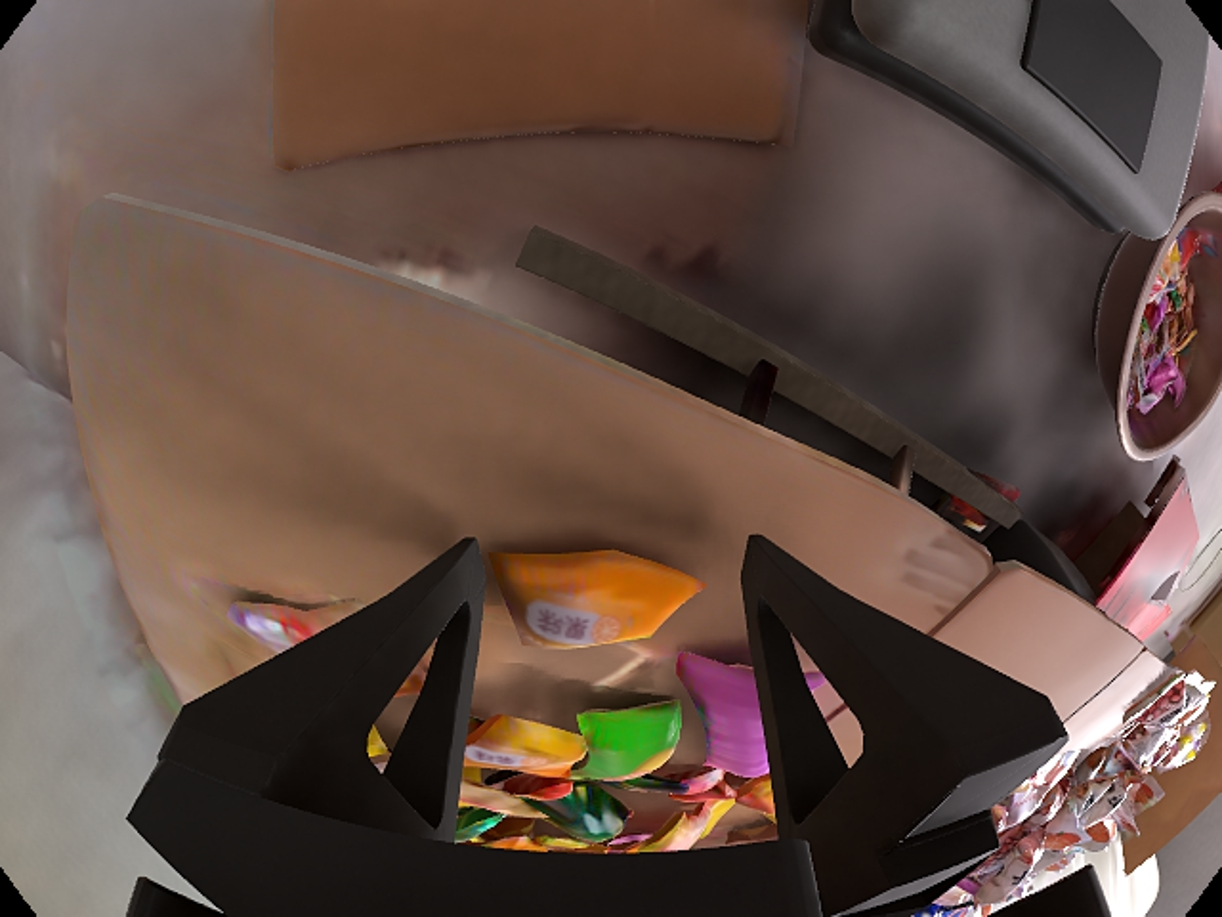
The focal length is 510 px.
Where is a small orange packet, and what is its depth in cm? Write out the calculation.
Pixel: (585, 612)
Opposite edges: (504, 601), (689, 598)
Apparent size = sqrt((689 - 504)^2 + (601 - 598)^2) = 185 px
Actual size ≈ 4.6 cm
Distance from the camera = focal length * actual size / apparent size = 510 * 4.6 / 185 = 12.7 cm
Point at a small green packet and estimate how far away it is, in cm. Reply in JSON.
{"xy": [604, 730], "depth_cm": 14.7}
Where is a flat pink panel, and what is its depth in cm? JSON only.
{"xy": [1150, 560], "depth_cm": 61.3}
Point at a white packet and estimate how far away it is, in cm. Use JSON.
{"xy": [1072, 797], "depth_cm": 26.4}
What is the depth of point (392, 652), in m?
0.065
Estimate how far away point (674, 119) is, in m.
0.443
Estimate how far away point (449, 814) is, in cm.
7.9
